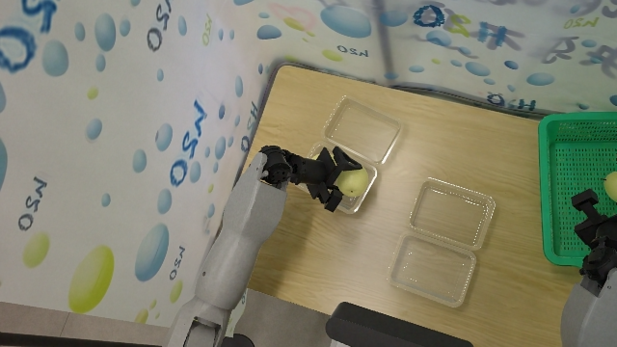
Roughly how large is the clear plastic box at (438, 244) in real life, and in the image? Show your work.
True size ≈ 27.0 cm
Endpoints: (421, 295), (458, 186)
Size in the image = √((458 - 421)² + (295 - 186)²) = 115 px
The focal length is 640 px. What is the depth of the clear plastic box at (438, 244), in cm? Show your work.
Depth = focal length · true size / size in the image = 640 · 27.0 / 115 = 150.3 cm
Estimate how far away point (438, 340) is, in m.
0.753
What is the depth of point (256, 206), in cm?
133.4
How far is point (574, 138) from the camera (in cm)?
151.7
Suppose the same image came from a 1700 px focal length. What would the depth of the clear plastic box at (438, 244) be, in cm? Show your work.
Depth = focal length · true size / size in the image = 1700 · 27.0 / 115 = 399.1 cm
